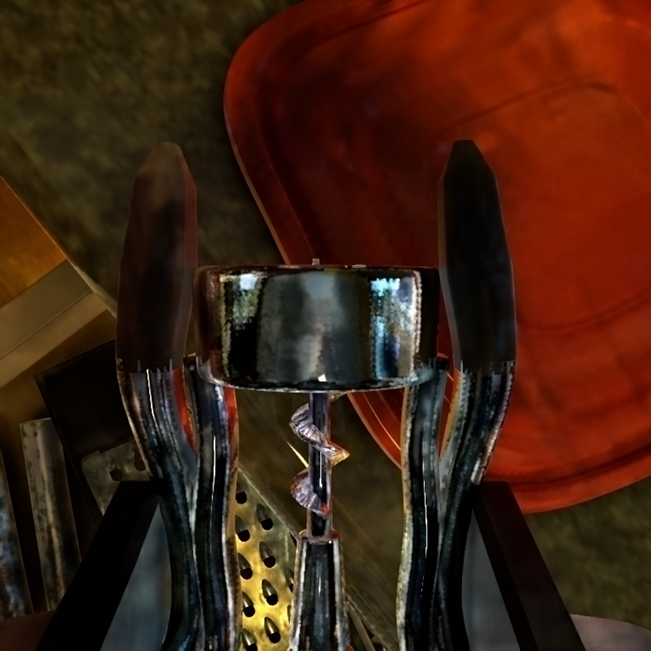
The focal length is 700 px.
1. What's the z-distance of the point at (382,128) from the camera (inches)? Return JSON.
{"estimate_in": 7.5}
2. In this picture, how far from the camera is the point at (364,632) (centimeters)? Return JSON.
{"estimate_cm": 34.0}
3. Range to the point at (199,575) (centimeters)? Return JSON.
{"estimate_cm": 9.9}
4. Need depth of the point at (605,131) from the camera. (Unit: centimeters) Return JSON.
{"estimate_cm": 19.8}
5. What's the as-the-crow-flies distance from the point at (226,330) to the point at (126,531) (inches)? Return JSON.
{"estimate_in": 1.2}
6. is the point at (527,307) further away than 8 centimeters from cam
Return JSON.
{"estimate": true}
